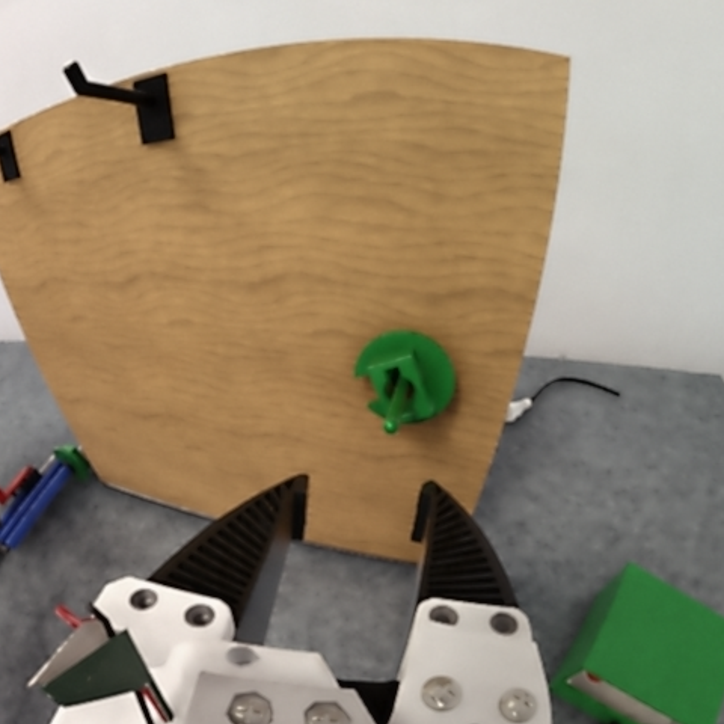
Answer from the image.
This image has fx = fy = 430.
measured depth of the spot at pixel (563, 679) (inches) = 6.2
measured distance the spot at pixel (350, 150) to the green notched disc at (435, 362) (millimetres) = 74
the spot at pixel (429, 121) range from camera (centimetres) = 10.4
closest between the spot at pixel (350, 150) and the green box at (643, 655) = spot at pixel (350, 150)
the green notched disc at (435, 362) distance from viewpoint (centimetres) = 14.4
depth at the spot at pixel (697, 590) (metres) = 0.203
